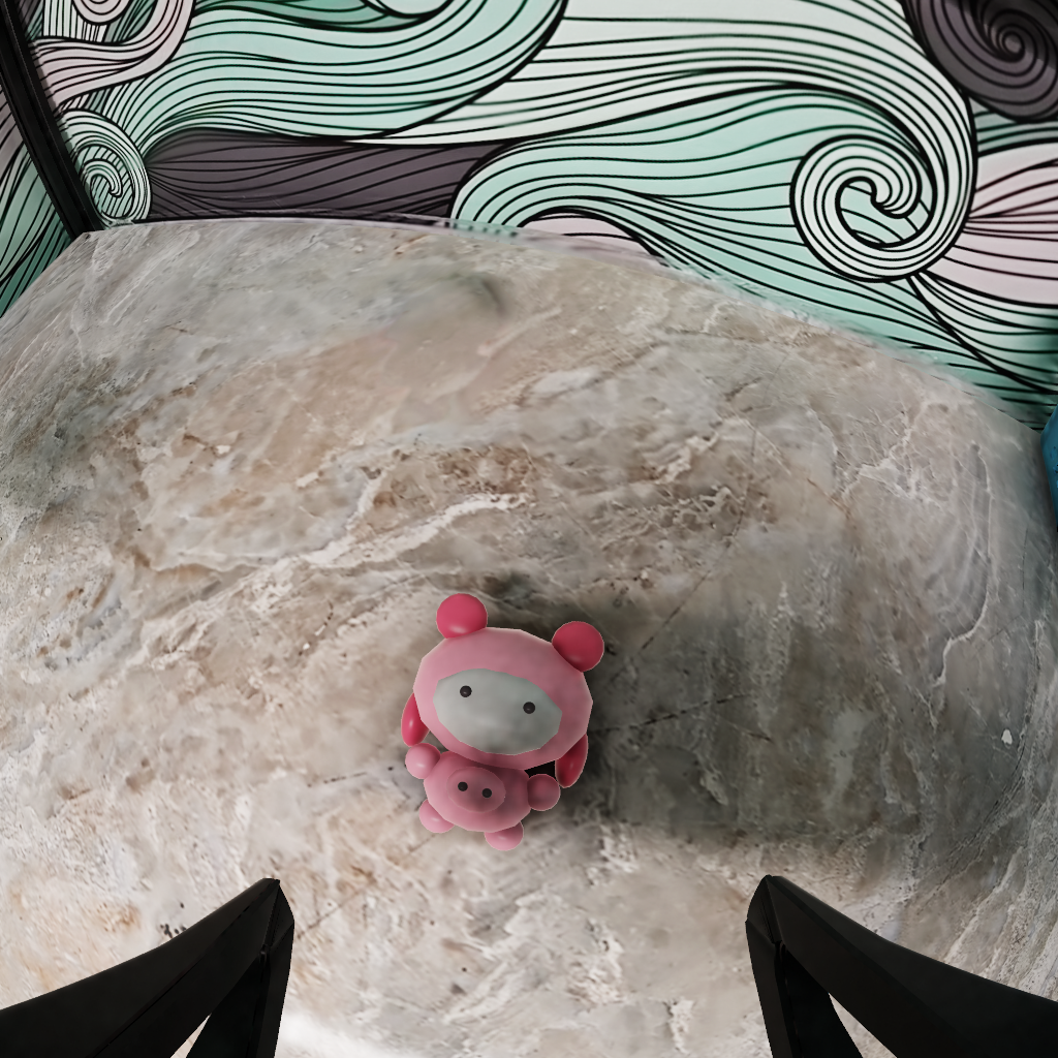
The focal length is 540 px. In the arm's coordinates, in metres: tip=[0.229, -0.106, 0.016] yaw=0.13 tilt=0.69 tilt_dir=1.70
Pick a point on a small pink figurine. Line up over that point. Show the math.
Small pink figurine: at (467, 697)
Where the gripper would land: (519, 865)
Offset right in the picture ≈ -0.014 m
Offset up in the picture ≈ 0.053 m
Picture right, in the arm's axes = (cos(yaw), sin(yaw)) = (cos(0.13), sin(0.13)) = (0.992, 0.130)
Picture up, in the arm's axes = (-sin(yaw), cos(yaw)) = (-0.130, 0.992)
Move = offset right · picture right + offset up · picture up = -0.014 · (0.992, 0.130) + 0.053 · (-0.130, 0.992) = (-0.021, 0.051) m
Goal = tip + move = (0.229, -0.106) + (-0.021, 0.051) = (0.208, -0.055) m
Distance to move = √((-0.021)² + 0.051²) = 0.055 m
Lined up to begin with (within 0.02 m)? 0.055 ≥ 0.02, so no
